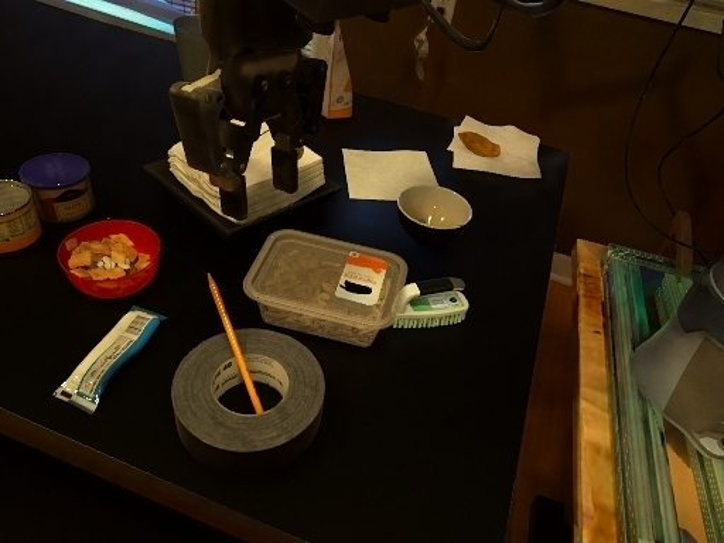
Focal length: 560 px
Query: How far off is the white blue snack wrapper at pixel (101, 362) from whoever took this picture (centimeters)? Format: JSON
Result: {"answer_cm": 61.0}
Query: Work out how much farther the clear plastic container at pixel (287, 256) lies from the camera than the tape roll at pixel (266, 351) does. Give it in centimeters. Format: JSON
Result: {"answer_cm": 9.9}
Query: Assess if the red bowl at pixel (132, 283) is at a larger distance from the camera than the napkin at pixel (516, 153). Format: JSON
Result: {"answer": false}
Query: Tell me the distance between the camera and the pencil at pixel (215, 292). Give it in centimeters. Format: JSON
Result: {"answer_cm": 60.7}
